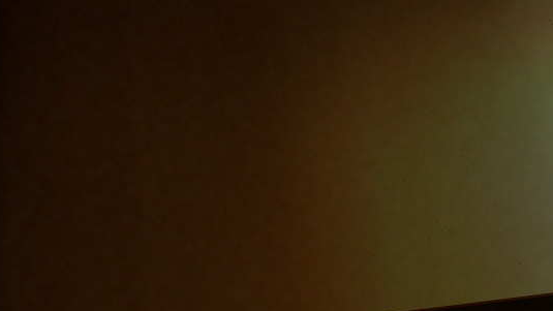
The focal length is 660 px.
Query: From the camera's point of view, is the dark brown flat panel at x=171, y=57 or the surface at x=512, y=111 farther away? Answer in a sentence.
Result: The dark brown flat panel at x=171, y=57 is deeper.
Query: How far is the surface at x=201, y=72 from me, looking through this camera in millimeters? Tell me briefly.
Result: Looks like 572 mm.
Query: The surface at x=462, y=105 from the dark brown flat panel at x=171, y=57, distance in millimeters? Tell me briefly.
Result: Looks like 249 mm.
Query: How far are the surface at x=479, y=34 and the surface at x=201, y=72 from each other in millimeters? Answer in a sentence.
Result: It comes to 226 mm.
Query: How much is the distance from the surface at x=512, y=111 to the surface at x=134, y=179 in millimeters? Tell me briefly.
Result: Roughly 304 mm in a straight line.
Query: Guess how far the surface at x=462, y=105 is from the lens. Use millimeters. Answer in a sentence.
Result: Its depth is about 511 mm.
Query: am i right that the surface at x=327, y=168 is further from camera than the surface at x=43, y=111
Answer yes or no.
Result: no
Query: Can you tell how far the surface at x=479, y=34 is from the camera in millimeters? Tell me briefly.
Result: 525 mm or so.
